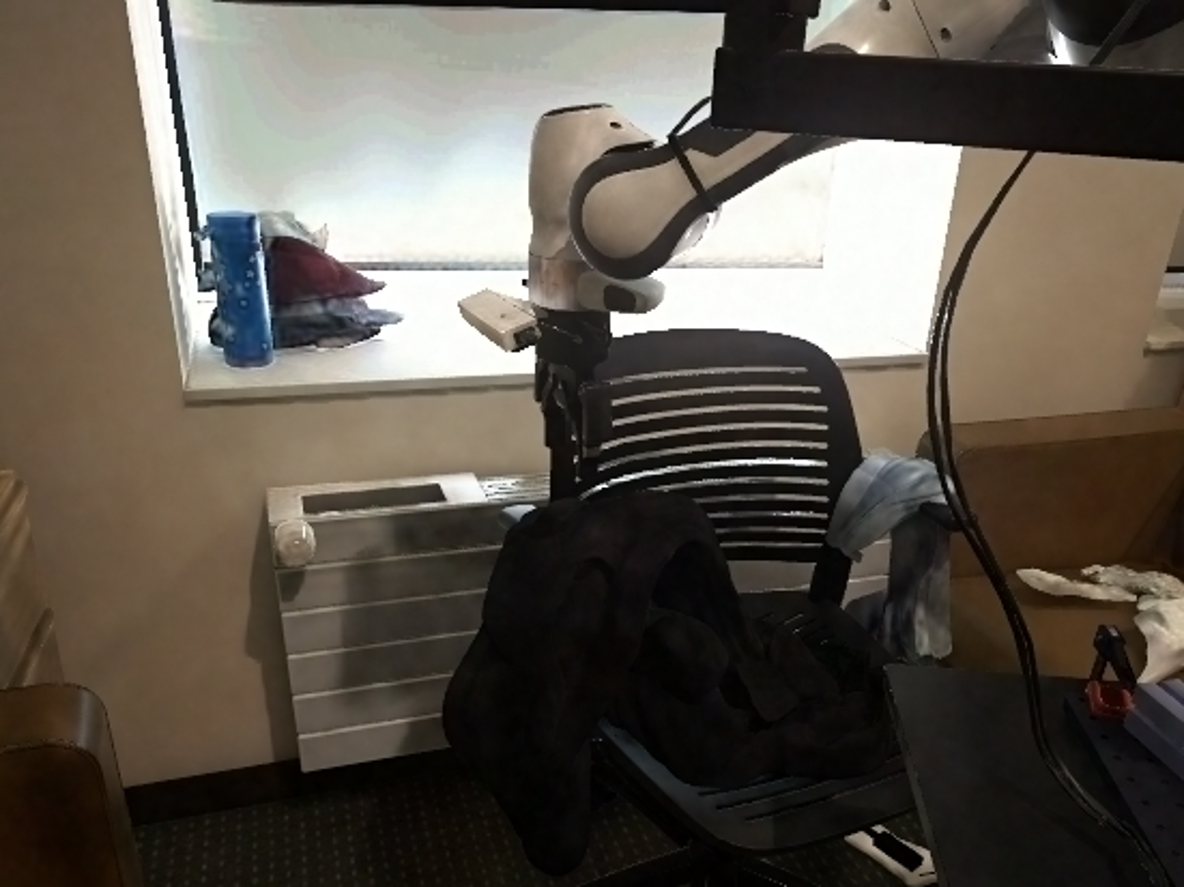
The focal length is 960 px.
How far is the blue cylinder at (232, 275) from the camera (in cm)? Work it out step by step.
True span ≈ 22.8 cm
Endpoints: (224, 210), (244, 369)
Apparent span = √((244 − 224)² + (369 − 210)²) = 160 px
Distance from the camera = focal length × true span / apparent span = 960 × 22.8 / 160 = 136.8 cm
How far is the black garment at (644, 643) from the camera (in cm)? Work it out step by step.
True span ≈ 34.3 cm
Endpoints: (597, 500), (692, 785)
Apparent span = √((692 − 597)² + (785 − 500)²) = 300 px
Distance from the camera = focal length × true span / apparent span = 960 × 34.3 / 300 = 109.8 cm
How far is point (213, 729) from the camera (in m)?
1.61
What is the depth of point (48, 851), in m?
0.84
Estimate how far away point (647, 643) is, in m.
1.12
